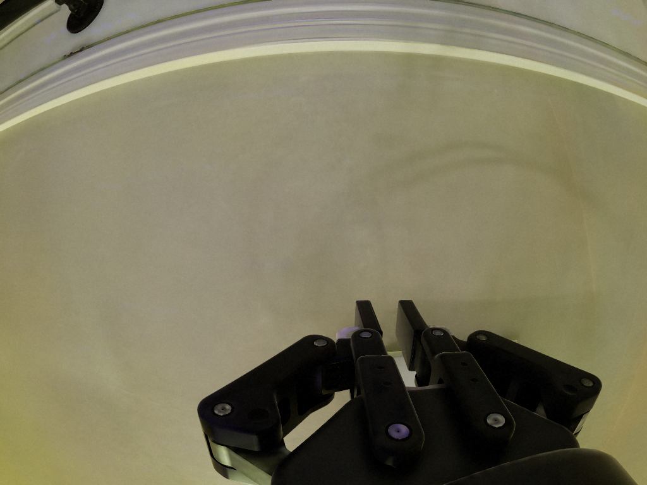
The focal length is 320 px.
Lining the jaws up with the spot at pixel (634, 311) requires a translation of 31.9 cm right and 5.0 cm down.
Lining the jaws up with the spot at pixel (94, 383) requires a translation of 28.9 cm left and 13.5 cm down.
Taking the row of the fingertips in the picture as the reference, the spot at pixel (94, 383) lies below it.
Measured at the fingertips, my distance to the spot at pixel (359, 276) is 8.0 cm.
